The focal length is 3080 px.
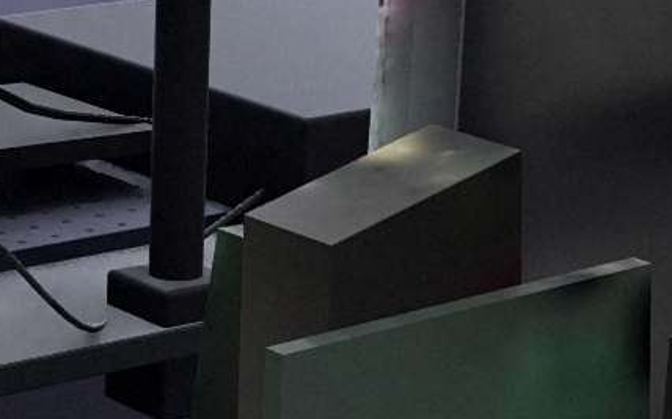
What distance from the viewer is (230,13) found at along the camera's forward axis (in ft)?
7.491

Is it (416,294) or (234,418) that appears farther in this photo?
(234,418)

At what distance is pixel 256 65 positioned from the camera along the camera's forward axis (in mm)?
2117

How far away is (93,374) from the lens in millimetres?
1800

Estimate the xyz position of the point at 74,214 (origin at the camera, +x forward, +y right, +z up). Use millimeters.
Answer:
(2021, -171, -3)

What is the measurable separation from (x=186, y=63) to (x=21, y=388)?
0.707ft

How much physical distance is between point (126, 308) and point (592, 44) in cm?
74.0

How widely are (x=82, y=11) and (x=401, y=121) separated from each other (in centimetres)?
119.5

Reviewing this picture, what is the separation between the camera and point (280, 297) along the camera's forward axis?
2.829 feet

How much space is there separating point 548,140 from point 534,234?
37 mm

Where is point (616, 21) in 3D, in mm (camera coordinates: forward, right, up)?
(1173, 107, 72)

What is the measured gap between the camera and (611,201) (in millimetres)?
1162

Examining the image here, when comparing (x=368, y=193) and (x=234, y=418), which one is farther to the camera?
(x=234, y=418)

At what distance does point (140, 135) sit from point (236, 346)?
108.0 centimetres

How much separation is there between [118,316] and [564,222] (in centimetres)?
73.9

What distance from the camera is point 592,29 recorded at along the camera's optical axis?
116.6 cm

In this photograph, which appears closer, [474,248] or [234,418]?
[474,248]

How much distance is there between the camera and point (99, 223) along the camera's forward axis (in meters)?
2.001

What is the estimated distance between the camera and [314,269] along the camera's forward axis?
2.782 feet

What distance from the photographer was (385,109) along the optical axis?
3.635 ft

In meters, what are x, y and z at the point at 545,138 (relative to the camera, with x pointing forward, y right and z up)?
(1.147, 0.078, 0.026)
